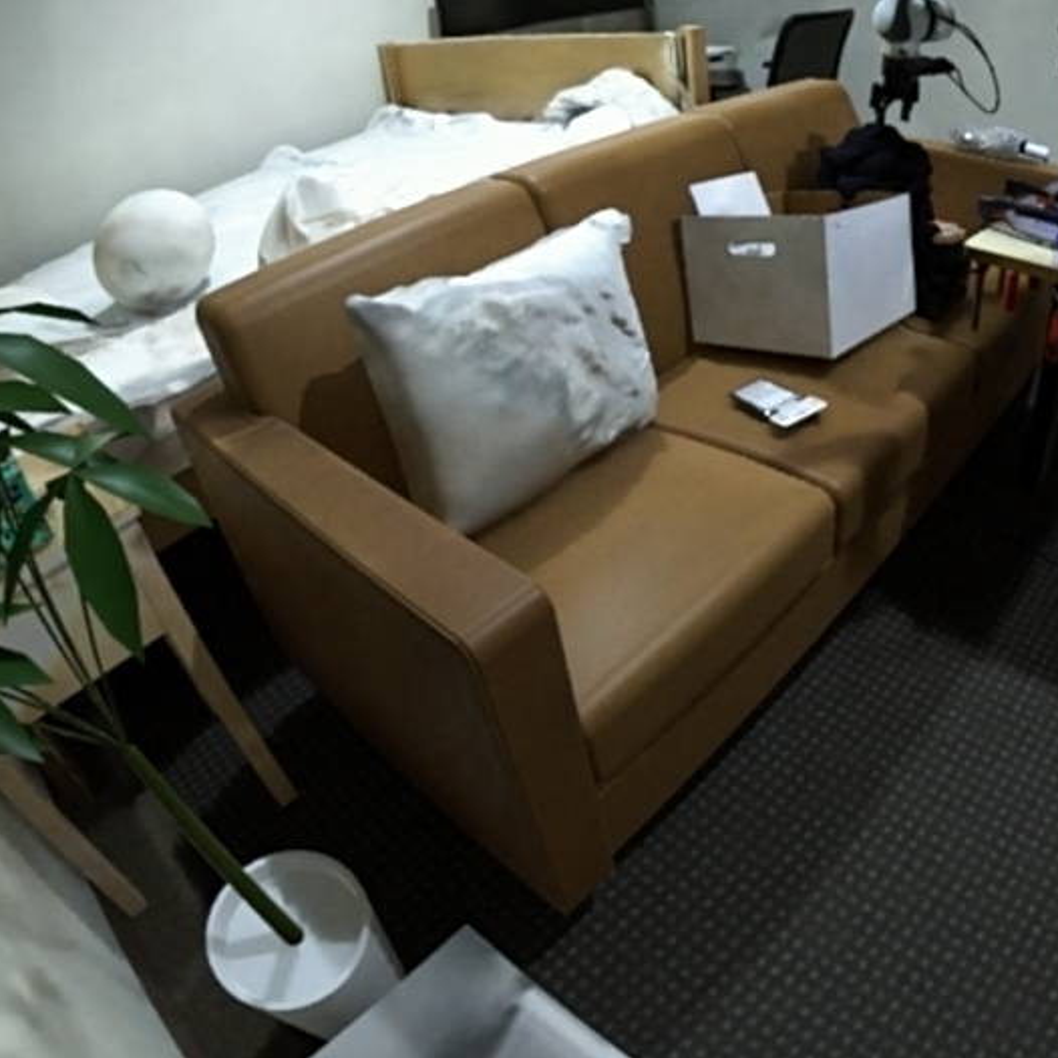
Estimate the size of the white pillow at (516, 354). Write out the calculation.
Physical size ≈ 33.5 cm
Edges: (487, 267), (558, 478)
Size in pixels = √((558 − 487)² + (478 − 267)²) = 223 px
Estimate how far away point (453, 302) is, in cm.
106.7
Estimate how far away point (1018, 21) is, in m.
2.576
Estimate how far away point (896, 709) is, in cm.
141.7
